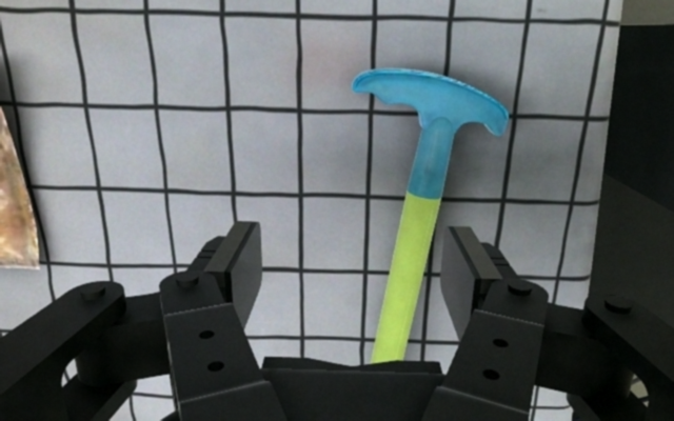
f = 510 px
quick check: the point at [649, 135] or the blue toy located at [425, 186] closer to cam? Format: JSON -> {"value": "blue toy located at [425, 186]"}
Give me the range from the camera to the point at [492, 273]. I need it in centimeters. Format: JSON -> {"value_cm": 12.0}
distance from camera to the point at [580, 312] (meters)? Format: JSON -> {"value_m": 0.112}
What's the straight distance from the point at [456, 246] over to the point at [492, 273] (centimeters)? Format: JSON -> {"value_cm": 1.8}
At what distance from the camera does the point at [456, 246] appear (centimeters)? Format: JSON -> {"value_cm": 13.7}
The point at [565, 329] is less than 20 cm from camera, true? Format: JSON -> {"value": true}
